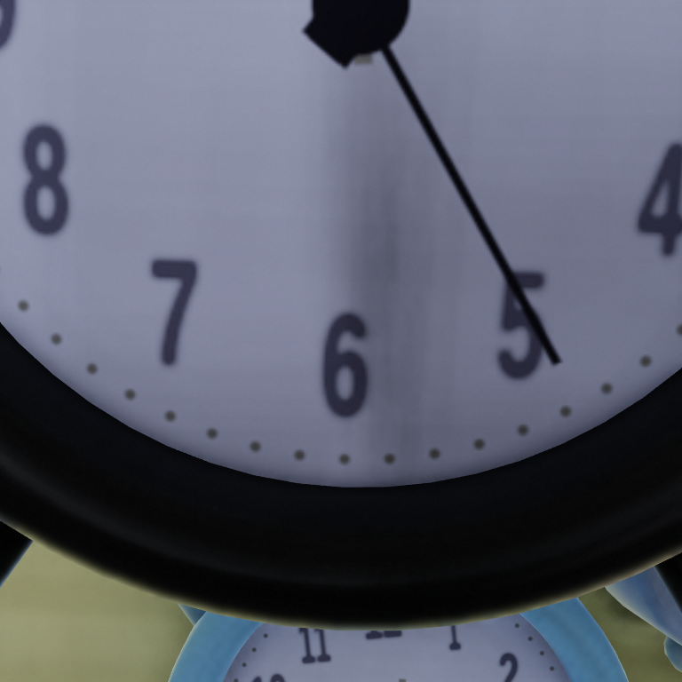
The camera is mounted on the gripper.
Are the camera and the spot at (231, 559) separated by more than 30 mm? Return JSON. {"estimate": true}
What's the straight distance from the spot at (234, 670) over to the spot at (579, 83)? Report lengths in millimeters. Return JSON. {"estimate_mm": 119}
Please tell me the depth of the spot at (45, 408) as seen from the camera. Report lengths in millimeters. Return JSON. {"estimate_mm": 50}
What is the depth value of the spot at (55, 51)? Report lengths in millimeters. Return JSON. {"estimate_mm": 50}
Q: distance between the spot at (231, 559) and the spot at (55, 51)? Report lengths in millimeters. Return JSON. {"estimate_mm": 37}
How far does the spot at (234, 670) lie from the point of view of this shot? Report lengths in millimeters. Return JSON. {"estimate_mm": 131}
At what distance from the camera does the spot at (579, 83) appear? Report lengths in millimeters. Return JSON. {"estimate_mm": 49}
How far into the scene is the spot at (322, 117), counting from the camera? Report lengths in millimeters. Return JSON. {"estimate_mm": 50}
